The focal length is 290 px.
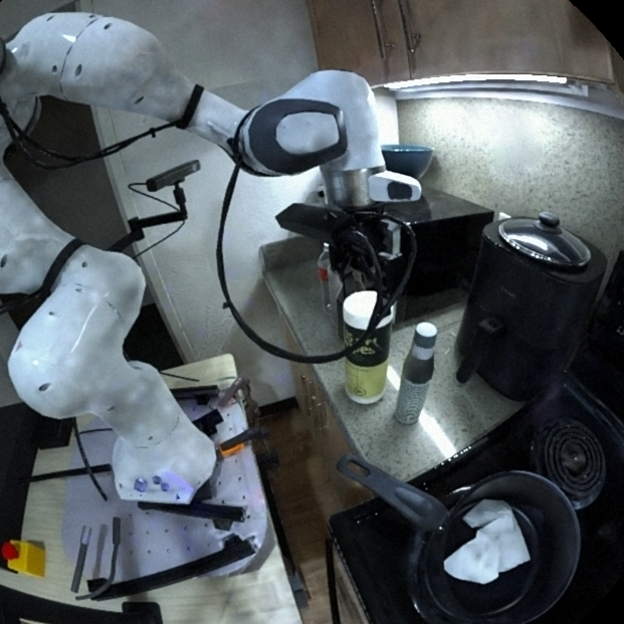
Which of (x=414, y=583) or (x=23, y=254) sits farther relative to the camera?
(x=414, y=583)

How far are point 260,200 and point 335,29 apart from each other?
0.618 m

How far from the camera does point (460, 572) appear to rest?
225 mm

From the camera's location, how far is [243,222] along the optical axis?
94.9cm

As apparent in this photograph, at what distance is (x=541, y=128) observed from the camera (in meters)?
0.440

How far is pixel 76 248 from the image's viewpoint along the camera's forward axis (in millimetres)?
247

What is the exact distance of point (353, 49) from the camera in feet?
1.781

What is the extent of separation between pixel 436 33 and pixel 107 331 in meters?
0.683

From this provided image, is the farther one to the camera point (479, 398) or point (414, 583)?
point (479, 398)

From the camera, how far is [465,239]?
641mm

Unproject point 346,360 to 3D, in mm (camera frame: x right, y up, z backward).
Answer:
(62, -87, -522)

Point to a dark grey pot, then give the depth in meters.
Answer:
(540, 517), 0.244 meters

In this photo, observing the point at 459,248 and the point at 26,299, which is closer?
the point at 26,299

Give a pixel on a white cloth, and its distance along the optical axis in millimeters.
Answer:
(508, 546), 233 millimeters

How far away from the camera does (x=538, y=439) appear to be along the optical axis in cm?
36.6

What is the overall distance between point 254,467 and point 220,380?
26.5 cm

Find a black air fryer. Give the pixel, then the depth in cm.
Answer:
(530, 287), 39.5 cm

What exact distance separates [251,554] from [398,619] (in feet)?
0.825

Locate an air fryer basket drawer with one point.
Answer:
(501, 361)

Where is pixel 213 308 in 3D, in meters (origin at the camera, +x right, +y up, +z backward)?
(-0.379, 0.012, -1.085)

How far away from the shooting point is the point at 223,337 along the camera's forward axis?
3.839 ft
